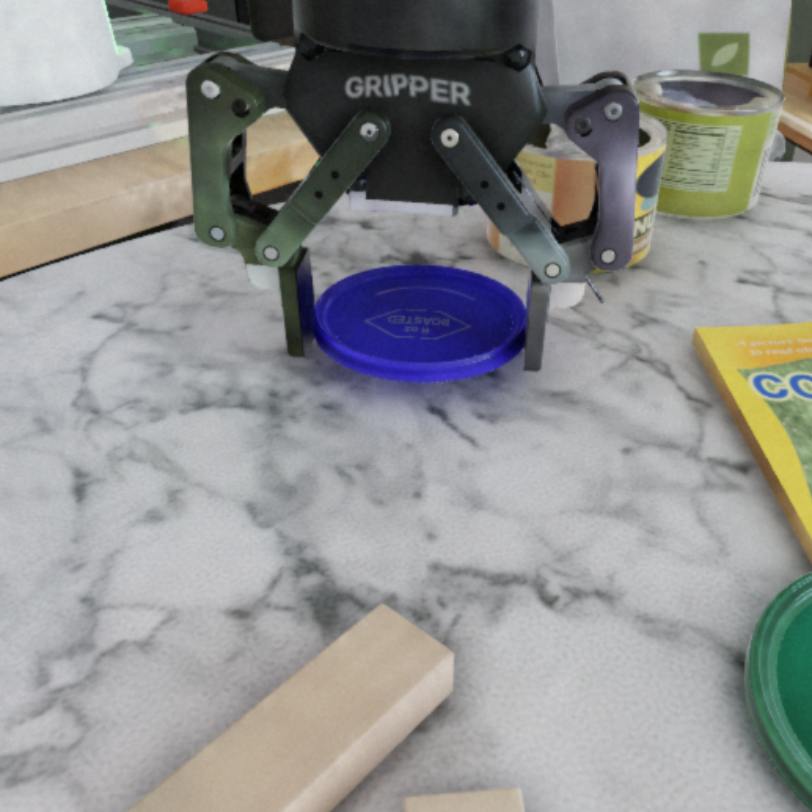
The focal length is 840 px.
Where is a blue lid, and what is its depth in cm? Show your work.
Location: (413, 332)
Opposite edges: (314, 317), (524, 330)
Size in pixels = √((524 − 314)² + (330 − 317)²) = 210 px
Actual size ≈ 8.3 cm
Depth = focal length × actual size / size in pixels = 840 × 8.3 / 210 = 33.2 cm
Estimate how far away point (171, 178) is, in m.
0.58
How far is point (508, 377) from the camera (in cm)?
33.4
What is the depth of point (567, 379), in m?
0.33
